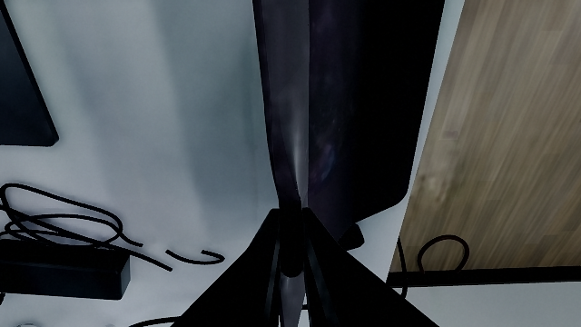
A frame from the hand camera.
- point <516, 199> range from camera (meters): 1.35
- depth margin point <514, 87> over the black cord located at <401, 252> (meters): 0.60
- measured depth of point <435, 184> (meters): 1.29
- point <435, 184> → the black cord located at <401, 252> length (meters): 0.95
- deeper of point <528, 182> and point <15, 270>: point <528, 182>
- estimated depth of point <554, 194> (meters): 1.35
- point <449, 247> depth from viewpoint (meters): 1.51
